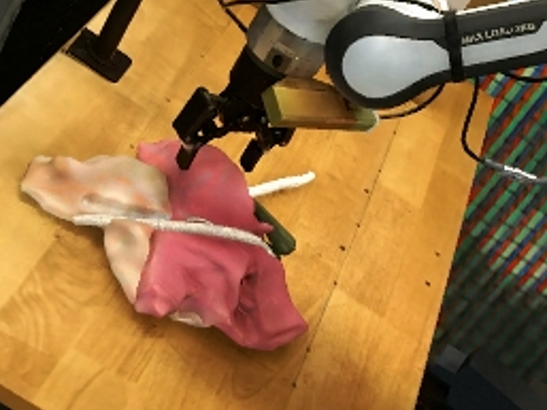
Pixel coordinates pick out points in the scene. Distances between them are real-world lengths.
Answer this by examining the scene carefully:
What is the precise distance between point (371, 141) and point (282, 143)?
0.446 meters

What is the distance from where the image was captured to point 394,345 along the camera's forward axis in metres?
1.485

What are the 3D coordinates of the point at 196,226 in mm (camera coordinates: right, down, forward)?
(-83, 23, 1324)

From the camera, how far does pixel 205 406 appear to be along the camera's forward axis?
48.98 inches

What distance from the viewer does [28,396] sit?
1.138 meters

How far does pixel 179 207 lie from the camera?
52.95 inches

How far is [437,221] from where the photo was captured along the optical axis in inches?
68.97

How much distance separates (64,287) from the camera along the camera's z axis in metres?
1.268

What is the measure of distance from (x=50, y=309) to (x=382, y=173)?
67.9 centimetres

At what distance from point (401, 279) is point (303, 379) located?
29.5 centimetres

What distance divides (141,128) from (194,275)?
30.7cm

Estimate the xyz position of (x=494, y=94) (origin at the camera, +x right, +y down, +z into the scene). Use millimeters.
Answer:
(438, -219, 2419)

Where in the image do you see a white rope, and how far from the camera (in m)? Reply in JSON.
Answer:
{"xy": [188, 230], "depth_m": 1.323}

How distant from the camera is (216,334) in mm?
1333

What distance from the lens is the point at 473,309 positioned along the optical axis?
263.9cm
